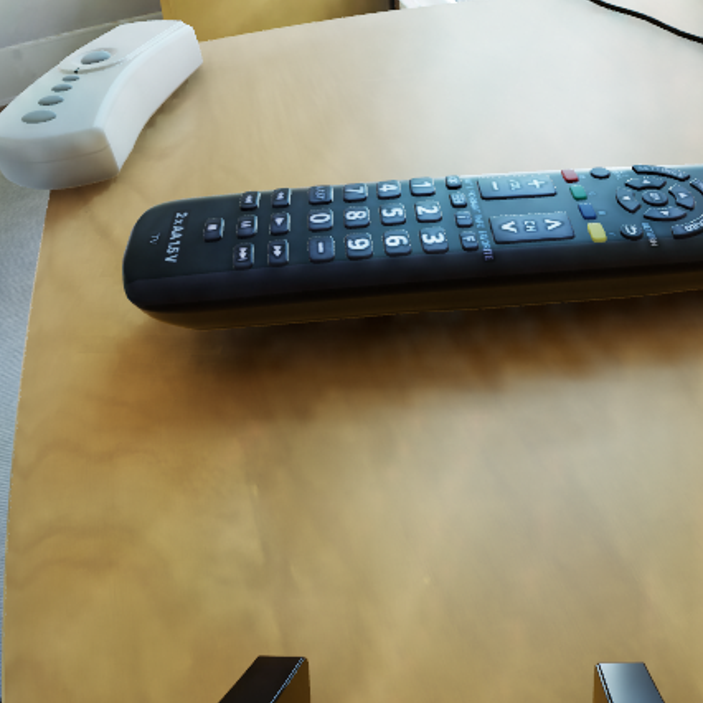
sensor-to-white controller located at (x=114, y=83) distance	34.9 centimetres
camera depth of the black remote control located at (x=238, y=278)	23.6 centimetres
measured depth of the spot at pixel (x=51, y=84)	35.3 centimetres
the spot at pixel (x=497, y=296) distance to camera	24.6 centimetres
